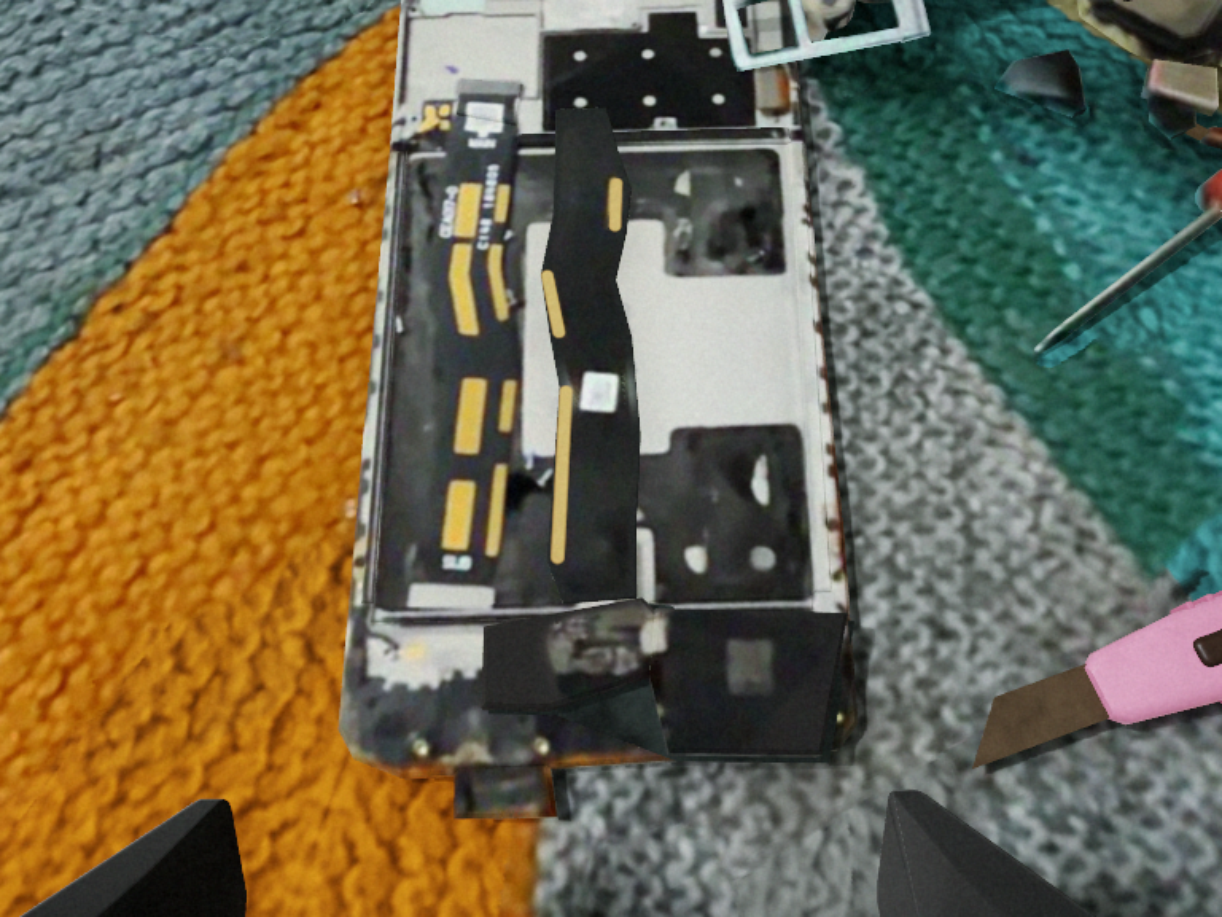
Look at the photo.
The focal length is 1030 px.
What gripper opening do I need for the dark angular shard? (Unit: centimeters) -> About 1.3 cm
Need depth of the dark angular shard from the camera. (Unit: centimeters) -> About 17.8 cm
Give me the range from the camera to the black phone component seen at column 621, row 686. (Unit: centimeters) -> About 14.0 cm
